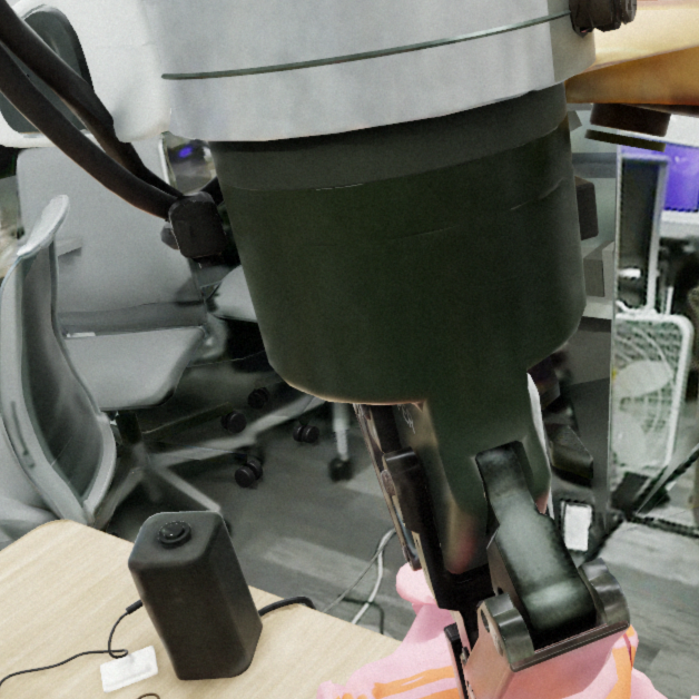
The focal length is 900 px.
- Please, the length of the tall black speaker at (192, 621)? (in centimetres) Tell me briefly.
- 19.3 cm, roughly.
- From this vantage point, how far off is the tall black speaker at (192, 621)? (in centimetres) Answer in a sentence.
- I'd estimate 94.5 cm.
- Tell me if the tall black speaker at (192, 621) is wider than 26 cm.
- No
